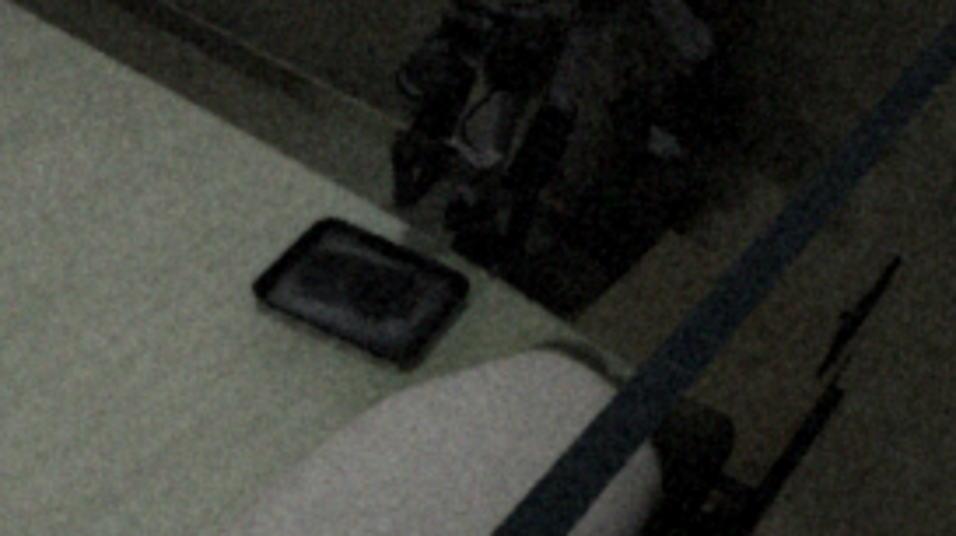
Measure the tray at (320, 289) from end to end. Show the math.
Actual size ≈ 24.7 cm
Edges: (285, 252), (441, 325)
Size in pixels = √((441 − 285)² + (325 − 252)²) = 172 px
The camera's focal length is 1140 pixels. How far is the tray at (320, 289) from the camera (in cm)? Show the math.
Distance = focal length × actual size / size in pixels = 1140 × 24.7 / 172 = 163.7 cm
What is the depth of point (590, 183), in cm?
249.9
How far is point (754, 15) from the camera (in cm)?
205.1
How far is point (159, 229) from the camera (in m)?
1.631
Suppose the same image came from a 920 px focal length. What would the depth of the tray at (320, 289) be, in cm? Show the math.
Distance = focal length × actual size / size in pixels = 920 × 24.7 / 172 = 132.1 cm
